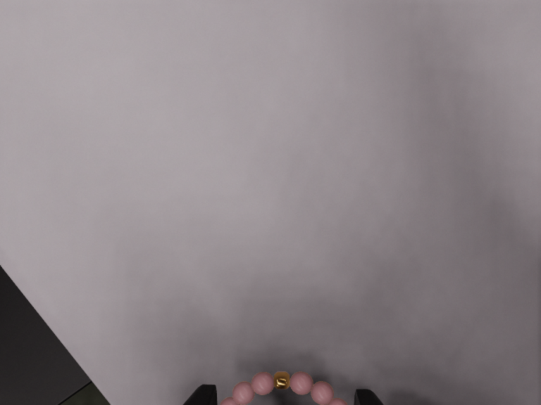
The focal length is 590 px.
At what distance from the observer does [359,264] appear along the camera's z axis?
120 millimetres

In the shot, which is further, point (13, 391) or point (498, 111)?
point (13, 391)

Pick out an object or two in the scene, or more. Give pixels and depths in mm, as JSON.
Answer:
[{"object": "pink bead bracelet", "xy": [325, 391], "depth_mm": 109}]

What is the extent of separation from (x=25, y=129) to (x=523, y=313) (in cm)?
10.8

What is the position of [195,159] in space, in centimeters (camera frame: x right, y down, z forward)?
(-1.5, -0.9, 11.9)

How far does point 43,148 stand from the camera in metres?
0.12

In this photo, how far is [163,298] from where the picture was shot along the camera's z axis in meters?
0.12

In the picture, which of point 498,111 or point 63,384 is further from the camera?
point 63,384

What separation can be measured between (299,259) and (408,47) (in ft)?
0.15

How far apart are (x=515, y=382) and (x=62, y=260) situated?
0.321 feet

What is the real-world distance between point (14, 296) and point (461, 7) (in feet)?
1.57

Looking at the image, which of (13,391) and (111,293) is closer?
(111,293)

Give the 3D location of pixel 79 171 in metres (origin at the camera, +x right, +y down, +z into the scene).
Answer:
(-0.039, -0.006, 0.120)

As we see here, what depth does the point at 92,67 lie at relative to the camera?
0.12 metres

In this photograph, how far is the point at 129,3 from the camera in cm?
11.5

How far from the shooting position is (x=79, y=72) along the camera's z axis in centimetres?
11.7

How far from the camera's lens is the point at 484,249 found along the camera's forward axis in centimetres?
11.8

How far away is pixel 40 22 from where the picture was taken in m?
0.12
